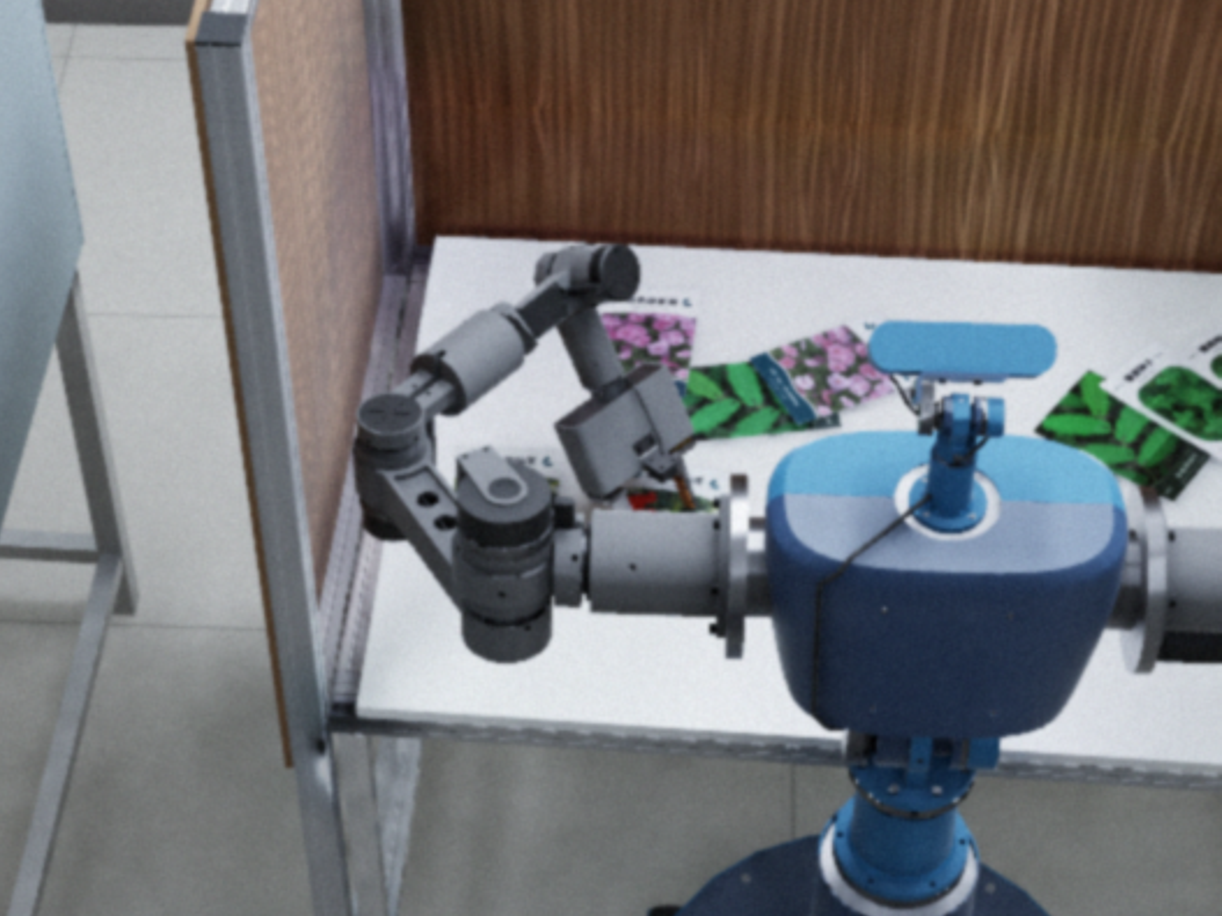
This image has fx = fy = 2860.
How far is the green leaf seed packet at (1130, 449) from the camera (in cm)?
329.3
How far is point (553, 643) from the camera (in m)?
2.974
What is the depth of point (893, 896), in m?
2.819
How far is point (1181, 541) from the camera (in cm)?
250.8
